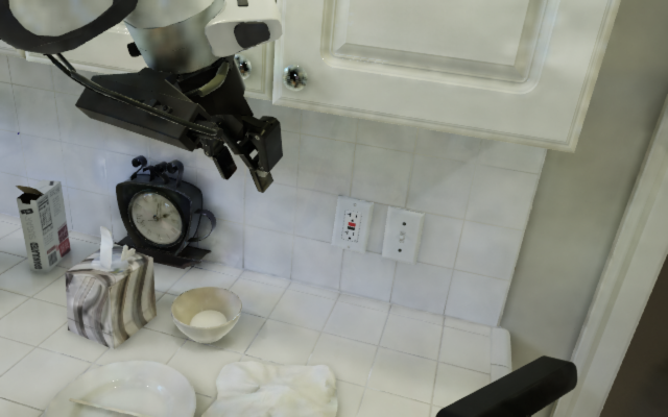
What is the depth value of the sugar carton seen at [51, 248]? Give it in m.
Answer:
1.126 m
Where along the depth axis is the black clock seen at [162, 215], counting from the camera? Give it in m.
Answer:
1.138 m
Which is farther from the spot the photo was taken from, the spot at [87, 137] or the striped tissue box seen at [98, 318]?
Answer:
The spot at [87, 137]
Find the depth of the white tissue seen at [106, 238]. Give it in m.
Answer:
0.926 m
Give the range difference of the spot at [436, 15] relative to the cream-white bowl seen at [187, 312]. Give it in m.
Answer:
-0.405 m
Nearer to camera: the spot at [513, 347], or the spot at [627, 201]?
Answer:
The spot at [627, 201]
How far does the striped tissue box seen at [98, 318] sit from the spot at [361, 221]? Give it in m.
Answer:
0.509 m
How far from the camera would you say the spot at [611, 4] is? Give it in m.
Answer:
0.552 m
